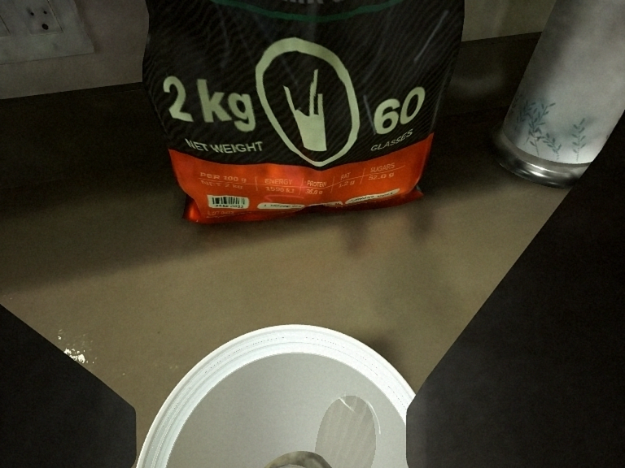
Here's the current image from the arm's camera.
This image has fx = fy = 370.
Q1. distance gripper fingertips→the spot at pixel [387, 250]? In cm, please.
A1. I estimate 33.0 centimeters.

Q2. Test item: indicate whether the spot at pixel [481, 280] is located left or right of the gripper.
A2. Right, judging by the image.

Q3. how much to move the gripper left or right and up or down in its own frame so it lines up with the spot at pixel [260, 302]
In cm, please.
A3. Go 4.1 centimeters left and 2.7 centimeters down.

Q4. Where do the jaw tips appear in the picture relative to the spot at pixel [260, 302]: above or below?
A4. The jaw tips appear below the spot at pixel [260, 302] in the picture.

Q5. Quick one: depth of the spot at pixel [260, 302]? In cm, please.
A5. 35.5 centimeters or so.

